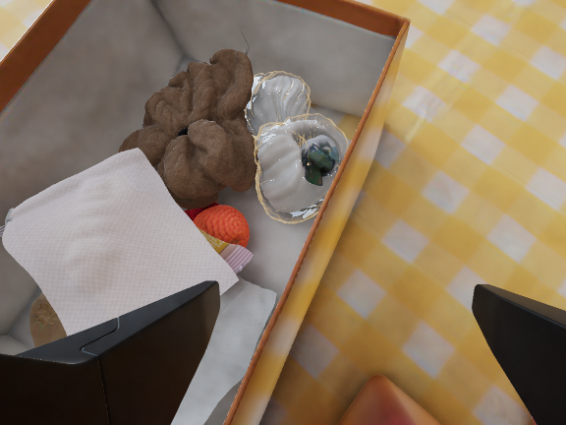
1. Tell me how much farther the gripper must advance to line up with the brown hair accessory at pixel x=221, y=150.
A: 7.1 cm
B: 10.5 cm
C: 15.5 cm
B
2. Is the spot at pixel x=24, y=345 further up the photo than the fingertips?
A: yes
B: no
B
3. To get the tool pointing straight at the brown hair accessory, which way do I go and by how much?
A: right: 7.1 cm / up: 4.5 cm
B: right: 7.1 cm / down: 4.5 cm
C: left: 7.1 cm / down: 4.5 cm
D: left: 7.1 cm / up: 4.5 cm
D
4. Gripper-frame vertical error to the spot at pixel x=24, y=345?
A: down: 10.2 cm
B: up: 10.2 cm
A
